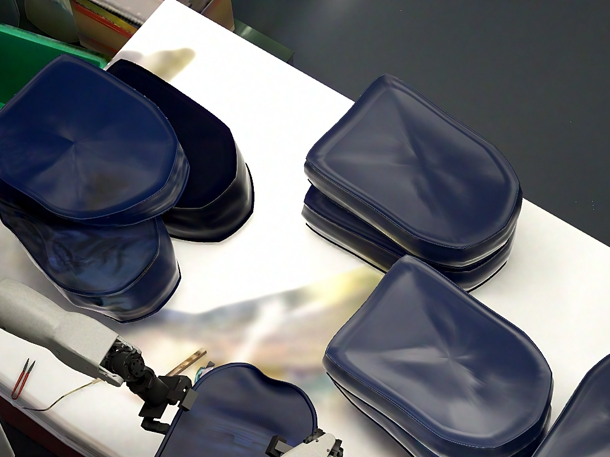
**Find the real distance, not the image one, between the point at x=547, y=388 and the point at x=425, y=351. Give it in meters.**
0.27 m

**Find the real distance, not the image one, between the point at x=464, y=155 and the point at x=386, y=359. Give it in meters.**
0.53 m

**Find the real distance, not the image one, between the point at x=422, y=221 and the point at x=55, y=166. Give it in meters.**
0.84 m

